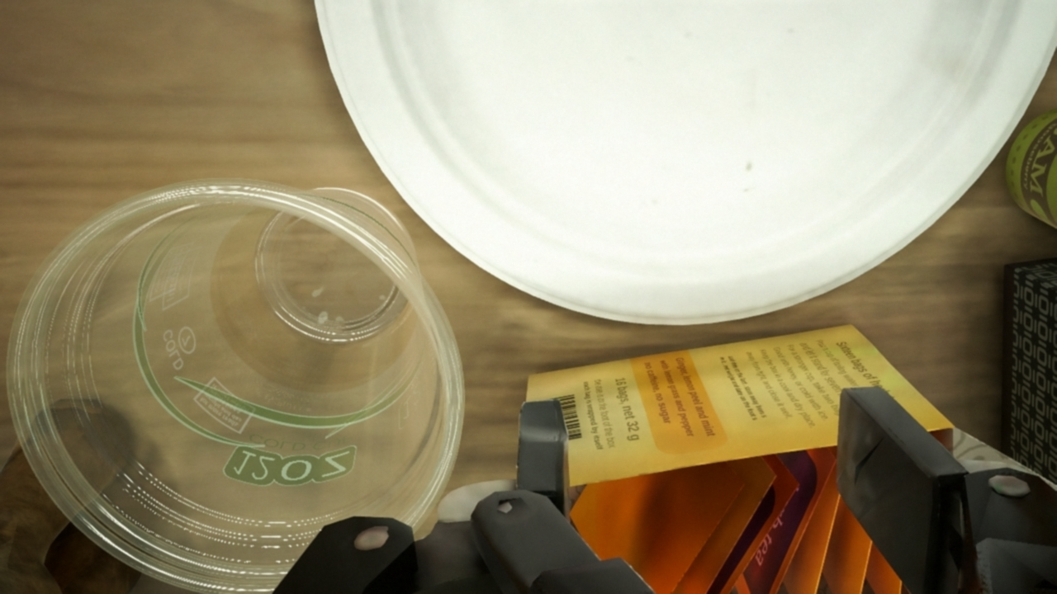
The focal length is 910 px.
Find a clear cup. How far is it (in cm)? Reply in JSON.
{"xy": [201, 434], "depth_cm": 24.3}
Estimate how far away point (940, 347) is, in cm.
31.6
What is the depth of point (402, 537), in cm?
11.7
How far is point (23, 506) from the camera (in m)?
0.270
